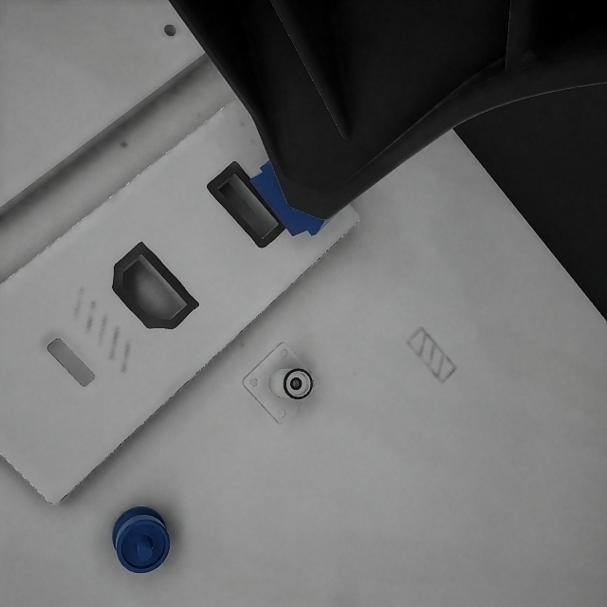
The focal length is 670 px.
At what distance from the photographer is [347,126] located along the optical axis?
126mm

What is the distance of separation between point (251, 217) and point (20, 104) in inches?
2.73

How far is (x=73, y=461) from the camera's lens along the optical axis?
6.75 inches

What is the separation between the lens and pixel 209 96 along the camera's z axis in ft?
0.659

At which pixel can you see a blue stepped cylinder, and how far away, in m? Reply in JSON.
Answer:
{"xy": [138, 543], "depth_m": 0.168}

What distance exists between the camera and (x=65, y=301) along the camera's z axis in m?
0.175

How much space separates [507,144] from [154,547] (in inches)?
6.92

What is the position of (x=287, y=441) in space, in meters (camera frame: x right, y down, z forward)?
(-0.005, 0.041, 0.198)

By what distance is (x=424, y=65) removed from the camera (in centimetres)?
10.5

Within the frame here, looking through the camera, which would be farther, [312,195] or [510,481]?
[510,481]

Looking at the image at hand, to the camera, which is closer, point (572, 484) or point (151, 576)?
point (151, 576)

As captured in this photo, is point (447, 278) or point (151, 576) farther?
point (447, 278)

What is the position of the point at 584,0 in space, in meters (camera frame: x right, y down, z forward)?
(0.034, -0.037, 0.082)

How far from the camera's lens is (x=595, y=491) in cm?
22.9

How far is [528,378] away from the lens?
22.5cm

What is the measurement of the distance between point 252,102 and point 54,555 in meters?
0.126

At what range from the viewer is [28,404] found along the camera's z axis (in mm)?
170

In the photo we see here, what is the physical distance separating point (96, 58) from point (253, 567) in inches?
5.82
